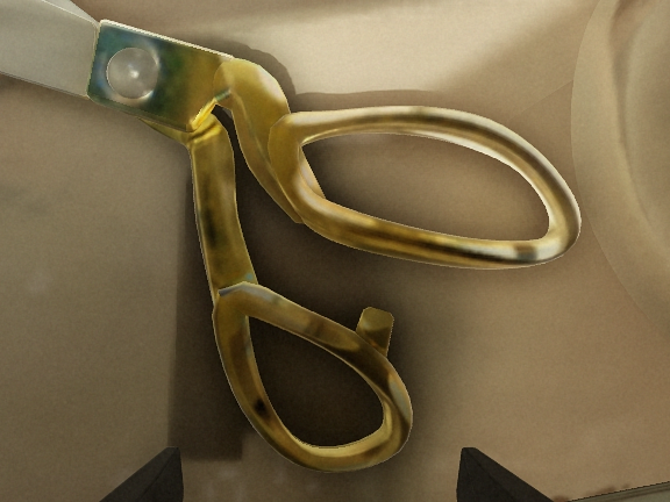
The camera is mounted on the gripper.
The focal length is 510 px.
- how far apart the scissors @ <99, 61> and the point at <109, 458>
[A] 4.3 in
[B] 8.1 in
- [A] 4.3 in
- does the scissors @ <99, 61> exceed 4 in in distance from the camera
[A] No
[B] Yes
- [B] Yes
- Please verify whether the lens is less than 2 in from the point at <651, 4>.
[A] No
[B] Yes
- [A] No
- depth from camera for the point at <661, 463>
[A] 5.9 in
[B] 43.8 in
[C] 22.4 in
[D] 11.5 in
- [A] 5.9 in
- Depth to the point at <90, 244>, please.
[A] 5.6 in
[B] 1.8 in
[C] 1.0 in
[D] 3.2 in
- [A] 5.6 in
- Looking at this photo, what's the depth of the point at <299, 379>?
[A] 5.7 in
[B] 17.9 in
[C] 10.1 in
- [A] 5.7 in
